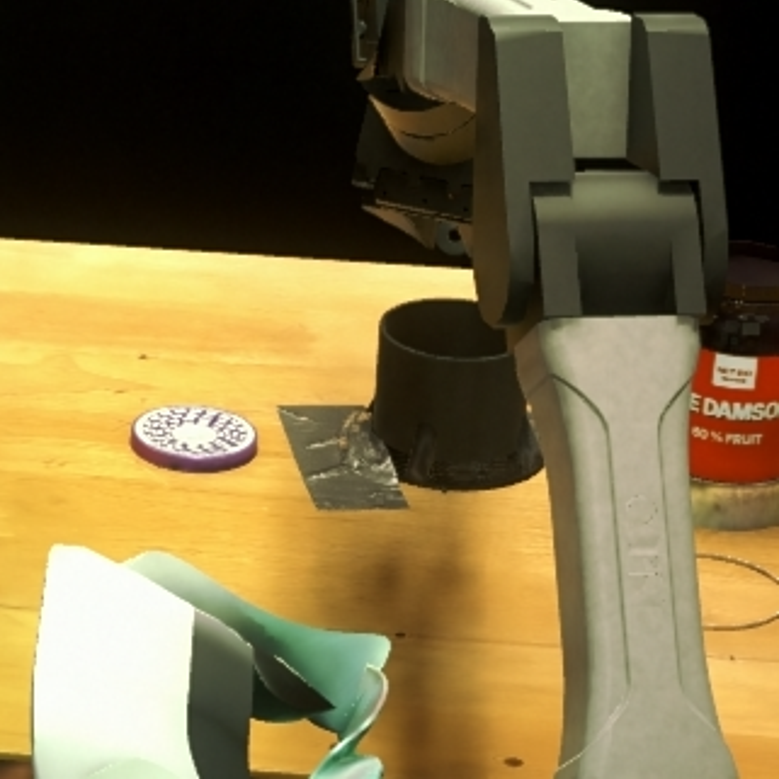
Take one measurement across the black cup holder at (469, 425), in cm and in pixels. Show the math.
True size ≈ 8.7 cm
Edges: (378, 326), (427, 487)
Size in pixels = √((427 - 378)² + (487 - 326)²) = 168 px
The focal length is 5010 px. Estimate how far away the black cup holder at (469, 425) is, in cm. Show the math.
Depth = focal length × true size / size in pixels = 5010 × 8.7 / 168 = 259.4 cm
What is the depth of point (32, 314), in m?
2.734
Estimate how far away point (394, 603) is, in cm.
243.5
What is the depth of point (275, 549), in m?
2.483
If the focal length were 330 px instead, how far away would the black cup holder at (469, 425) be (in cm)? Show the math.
Depth = focal length × true size / size in pixels = 330 × 8.7 / 168 = 17.1 cm
